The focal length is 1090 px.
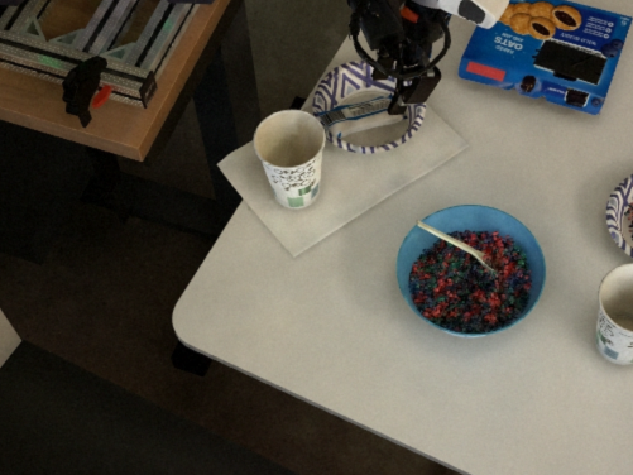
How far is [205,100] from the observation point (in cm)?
179.4

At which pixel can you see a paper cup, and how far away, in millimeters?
[279,143], 1396 millimeters

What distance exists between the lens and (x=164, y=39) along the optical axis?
1485mm

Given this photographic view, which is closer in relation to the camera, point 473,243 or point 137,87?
point 473,243

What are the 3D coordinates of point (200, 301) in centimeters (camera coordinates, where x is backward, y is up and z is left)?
(-136.1, -7.9, 14.5)

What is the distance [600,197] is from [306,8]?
4.476 feet

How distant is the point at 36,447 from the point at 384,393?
0.551 meters

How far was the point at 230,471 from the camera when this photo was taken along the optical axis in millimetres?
1512

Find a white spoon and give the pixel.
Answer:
[480, 254]

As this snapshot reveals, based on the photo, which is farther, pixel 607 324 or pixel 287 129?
pixel 287 129

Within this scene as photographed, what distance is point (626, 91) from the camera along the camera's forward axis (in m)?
1.478

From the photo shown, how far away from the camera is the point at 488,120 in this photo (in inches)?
57.86

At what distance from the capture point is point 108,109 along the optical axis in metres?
1.477

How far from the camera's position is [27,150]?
2231mm

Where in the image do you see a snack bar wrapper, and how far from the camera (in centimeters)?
(354,120), 143.7 centimeters

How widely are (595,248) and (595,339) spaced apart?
5.05 inches

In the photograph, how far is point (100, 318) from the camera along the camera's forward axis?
2.208 meters

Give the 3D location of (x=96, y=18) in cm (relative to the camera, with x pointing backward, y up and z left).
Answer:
(-150.9, 30.2, 30.3)

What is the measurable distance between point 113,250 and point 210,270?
0.953 metres

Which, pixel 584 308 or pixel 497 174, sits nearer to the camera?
pixel 584 308
